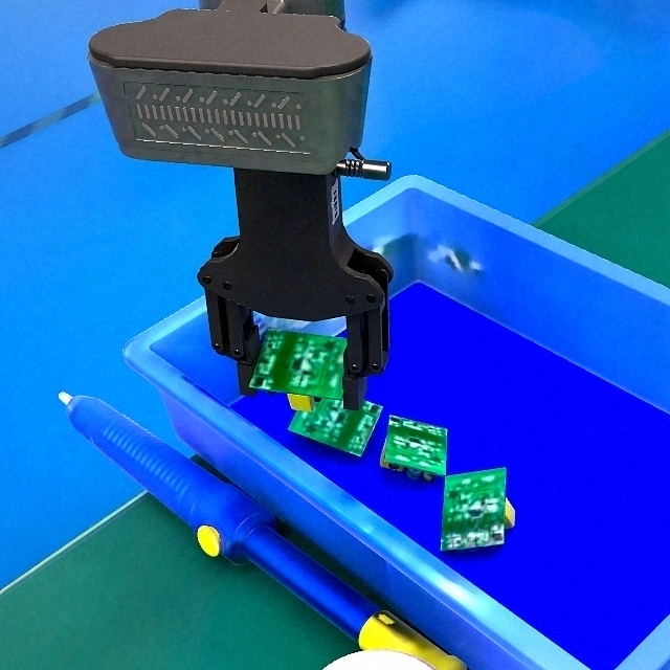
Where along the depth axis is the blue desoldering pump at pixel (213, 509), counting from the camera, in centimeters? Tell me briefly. Maybe 63.5cm.
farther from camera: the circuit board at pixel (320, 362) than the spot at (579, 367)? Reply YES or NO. NO
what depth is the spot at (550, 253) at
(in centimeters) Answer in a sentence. It's 71.6cm away.
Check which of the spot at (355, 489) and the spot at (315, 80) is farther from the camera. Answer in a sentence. The spot at (355, 489) lies farther out.
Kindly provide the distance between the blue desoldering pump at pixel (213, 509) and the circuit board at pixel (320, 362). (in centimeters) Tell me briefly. Close to 11.6cm.
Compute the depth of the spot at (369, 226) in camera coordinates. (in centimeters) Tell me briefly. About 77.5cm from the camera.
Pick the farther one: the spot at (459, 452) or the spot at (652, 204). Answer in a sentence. The farther one is the spot at (652, 204).
